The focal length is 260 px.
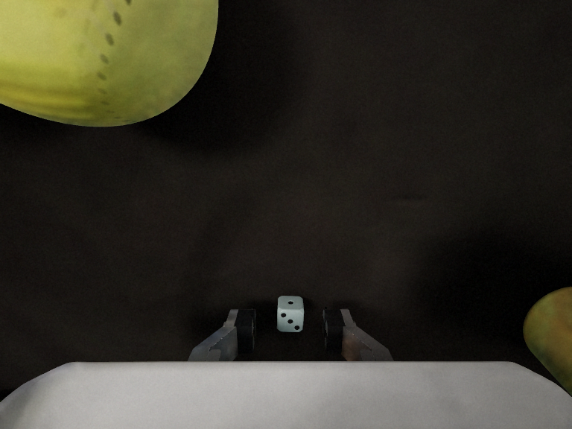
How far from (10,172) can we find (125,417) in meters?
0.151

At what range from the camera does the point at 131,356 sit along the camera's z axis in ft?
0.595

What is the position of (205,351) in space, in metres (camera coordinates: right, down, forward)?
(-0.037, 0.063, 0.119)

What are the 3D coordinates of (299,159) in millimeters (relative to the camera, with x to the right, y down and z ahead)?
(7, -31, 145)

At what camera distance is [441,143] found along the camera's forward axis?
0.466ft

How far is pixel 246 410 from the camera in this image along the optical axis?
0.282 feet

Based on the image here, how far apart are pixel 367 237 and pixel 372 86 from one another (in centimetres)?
8.4

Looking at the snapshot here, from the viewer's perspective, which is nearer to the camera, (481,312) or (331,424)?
(331,424)

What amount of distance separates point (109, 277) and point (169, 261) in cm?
4.1

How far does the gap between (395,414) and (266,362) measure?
0.160 feet

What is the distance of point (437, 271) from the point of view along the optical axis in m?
0.163

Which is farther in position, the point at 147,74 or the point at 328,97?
the point at 328,97

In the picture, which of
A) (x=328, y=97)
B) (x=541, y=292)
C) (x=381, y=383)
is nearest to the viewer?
(x=381, y=383)

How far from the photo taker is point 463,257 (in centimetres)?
16.0

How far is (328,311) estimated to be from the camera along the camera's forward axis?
0.149 meters

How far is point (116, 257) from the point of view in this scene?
161 mm

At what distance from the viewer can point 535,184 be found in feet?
0.485
